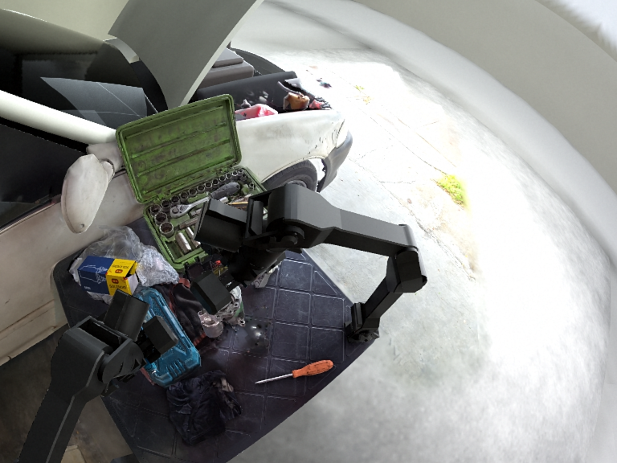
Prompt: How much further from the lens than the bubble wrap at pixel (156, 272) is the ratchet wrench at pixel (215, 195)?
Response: 230 millimetres

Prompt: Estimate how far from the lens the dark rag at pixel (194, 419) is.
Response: 551 millimetres

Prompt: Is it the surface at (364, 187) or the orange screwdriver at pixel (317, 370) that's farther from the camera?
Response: the surface at (364, 187)

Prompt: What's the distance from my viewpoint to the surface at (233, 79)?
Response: 1387 millimetres

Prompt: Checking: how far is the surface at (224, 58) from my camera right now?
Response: 1334 millimetres

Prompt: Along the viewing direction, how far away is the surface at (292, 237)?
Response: 344 millimetres

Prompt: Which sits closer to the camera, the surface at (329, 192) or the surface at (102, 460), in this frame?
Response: the surface at (102, 460)

